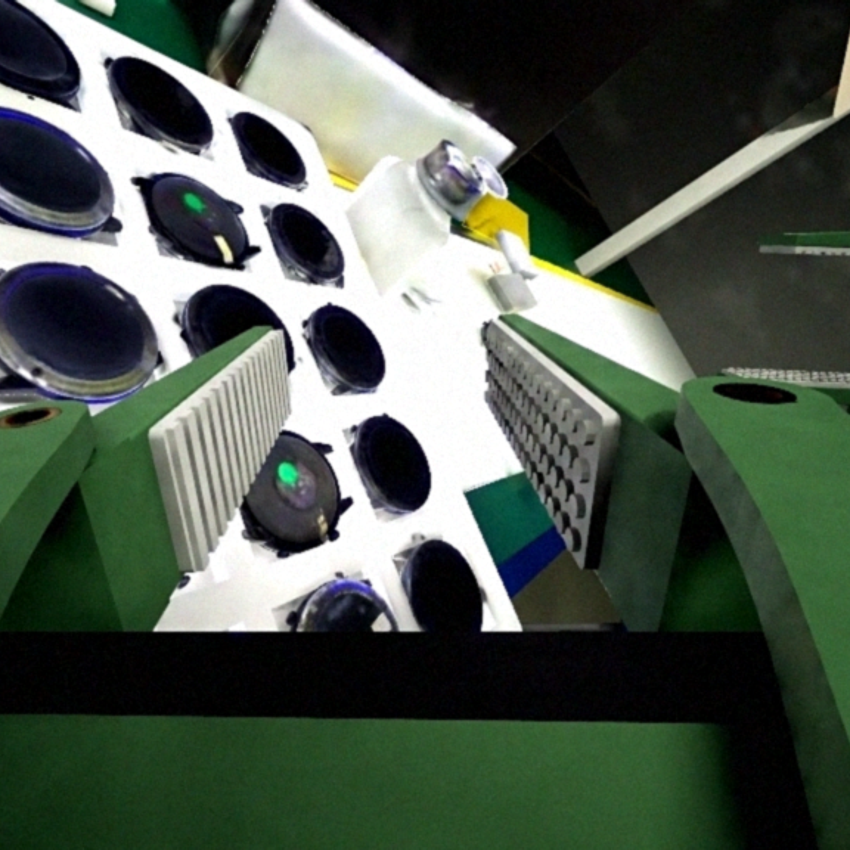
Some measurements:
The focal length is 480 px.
lateral correction for the watch case at (456, 596) = Right by 1.4 inches.
gripper move toward the spot at pixel (145, 366) = Left by 3.2 inches, then down by 0.4 inches, then forward by 1.4 inches.
the spot at pixel (207, 173) fingertip range = 6.9 inches.
the spot at pixel (520, 61) distance from fingertips = 16.9 inches.
Wrist-cam up/down from the tool axis toward the watch case at (456, 596) = Down.
